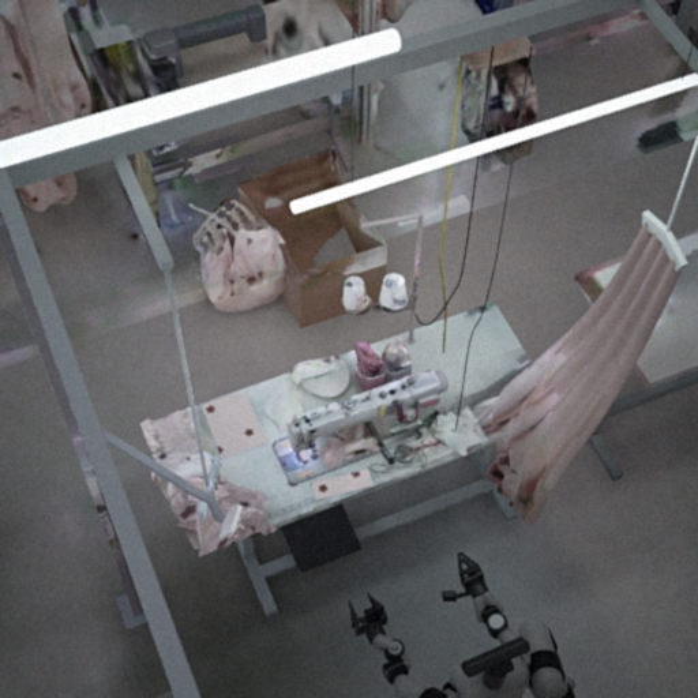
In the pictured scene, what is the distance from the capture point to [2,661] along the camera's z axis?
4.53 metres

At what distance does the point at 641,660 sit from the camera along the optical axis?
4550mm

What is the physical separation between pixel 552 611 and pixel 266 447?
1342 millimetres

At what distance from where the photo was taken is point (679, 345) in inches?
173.59

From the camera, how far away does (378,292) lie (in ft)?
17.79

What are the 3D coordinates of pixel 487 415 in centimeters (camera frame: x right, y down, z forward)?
(47.9, 22.9, 423.8)

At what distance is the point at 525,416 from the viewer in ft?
13.55

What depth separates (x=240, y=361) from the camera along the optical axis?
17.383 ft

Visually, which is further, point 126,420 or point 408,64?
point 126,420

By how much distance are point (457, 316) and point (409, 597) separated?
1102 mm

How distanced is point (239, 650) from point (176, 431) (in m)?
0.94

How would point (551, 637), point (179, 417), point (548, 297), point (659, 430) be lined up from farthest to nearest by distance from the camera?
point (548, 297)
point (659, 430)
point (179, 417)
point (551, 637)

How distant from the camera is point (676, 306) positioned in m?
4.51

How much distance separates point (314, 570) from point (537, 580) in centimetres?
86.5

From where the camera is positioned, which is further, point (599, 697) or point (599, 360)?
point (599, 697)

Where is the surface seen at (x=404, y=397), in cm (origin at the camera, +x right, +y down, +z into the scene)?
(18.2, 15.9, 402.8)

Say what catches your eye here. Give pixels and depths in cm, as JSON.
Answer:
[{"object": "pink flower print fabric", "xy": [241, 426], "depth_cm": 420.4}, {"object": "white sewing machine", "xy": [375, 404], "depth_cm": 400.8}, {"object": "hanger", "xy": [672, 247], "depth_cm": 345.6}]

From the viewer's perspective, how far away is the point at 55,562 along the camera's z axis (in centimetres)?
476.1
